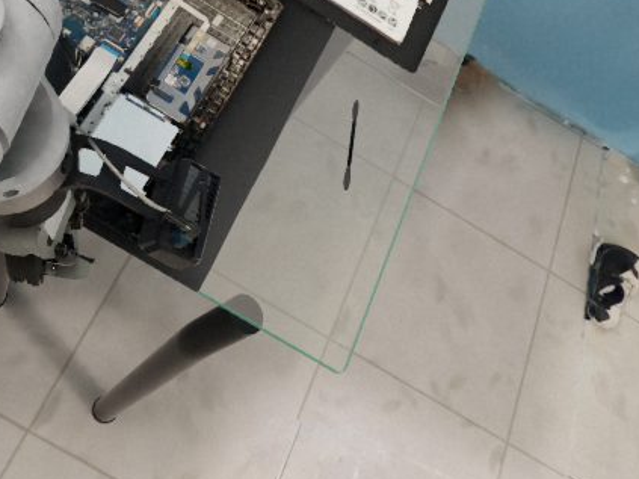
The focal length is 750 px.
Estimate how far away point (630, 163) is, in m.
2.076
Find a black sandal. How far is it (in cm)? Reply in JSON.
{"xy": [605, 309], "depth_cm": 182.2}
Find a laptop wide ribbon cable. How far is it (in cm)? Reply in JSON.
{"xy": [74, 88], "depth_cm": 77.2}
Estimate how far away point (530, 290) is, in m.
1.800
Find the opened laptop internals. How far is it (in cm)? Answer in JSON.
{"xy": [123, 0], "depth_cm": 84.1}
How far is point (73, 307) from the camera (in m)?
1.456
